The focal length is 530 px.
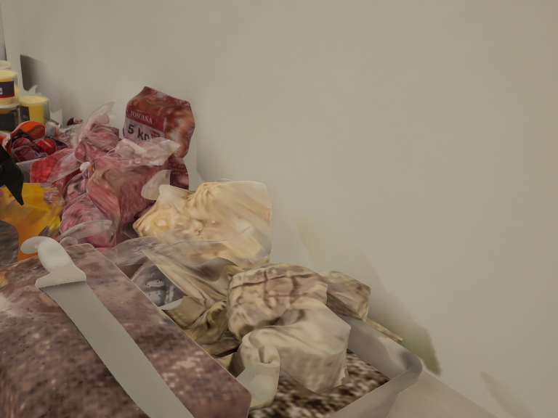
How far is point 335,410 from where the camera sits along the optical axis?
0.695 m

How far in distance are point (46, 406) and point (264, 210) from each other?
60.6 centimetres

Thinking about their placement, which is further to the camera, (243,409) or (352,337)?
(352,337)

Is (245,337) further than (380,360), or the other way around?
(380,360)

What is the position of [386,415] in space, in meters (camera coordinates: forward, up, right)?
(0.752, -0.291, 0.152)

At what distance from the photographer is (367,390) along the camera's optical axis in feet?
2.406

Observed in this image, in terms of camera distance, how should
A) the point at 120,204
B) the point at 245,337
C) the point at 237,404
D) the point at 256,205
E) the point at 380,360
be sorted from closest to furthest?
1. the point at 237,404
2. the point at 245,337
3. the point at 380,360
4. the point at 256,205
5. the point at 120,204

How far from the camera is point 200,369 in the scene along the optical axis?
0.556 metres

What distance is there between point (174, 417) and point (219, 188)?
24.54 inches

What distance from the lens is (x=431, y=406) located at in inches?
32.66

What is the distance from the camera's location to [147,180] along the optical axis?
115.2 cm

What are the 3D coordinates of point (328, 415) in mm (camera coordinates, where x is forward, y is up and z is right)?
(686, -266, 63)

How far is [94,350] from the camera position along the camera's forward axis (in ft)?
1.790

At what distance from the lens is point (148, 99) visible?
1.340 metres

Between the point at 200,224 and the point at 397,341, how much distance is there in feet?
1.439

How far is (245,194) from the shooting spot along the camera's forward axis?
3.461ft

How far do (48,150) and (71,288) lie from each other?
0.986m
